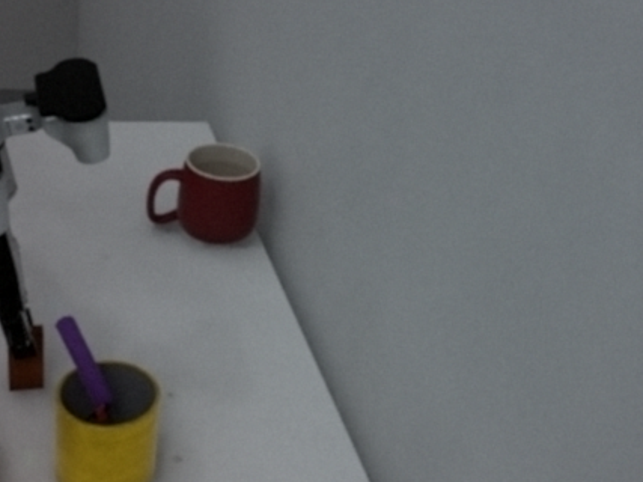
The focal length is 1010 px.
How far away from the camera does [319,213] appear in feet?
3.13

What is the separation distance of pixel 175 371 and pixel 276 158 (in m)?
0.28

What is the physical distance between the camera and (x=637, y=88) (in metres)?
0.49

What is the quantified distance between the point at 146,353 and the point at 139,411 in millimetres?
125

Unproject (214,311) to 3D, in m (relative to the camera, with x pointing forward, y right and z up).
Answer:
(0.996, -0.105, -0.069)

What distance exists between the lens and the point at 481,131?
2.110ft

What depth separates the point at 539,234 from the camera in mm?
579

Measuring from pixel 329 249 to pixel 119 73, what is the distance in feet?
4.50

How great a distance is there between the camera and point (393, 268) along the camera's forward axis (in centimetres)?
78.9

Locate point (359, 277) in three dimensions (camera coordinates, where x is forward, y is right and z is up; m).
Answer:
(0.862, 0.032, -0.032)

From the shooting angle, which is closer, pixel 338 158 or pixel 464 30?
pixel 464 30

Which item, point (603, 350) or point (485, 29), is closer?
point (603, 350)

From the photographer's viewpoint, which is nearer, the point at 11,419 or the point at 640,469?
the point at 640,469

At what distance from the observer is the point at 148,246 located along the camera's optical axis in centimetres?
107.3

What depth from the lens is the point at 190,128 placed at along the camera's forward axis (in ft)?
4.30

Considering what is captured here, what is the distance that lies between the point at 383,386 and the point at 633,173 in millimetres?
374

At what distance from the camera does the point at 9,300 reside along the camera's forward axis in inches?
31.20

